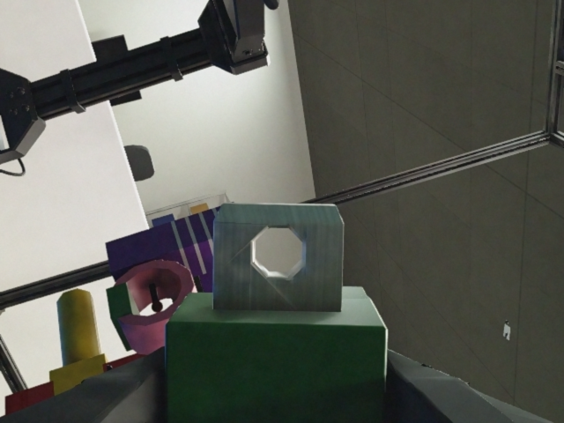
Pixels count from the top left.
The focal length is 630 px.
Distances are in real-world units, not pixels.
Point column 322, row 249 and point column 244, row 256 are 2 centimeters apart.
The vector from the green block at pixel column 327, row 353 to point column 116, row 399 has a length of 4 centimeters.
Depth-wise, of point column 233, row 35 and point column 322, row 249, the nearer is point column 322, row 249.
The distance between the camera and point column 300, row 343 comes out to 13 centimeters.
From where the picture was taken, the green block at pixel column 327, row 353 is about 13 centimeters away.
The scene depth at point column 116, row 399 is 12 centimeters.
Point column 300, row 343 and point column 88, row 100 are 61 centimeters apart.
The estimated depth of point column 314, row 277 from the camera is 14 centimeters.
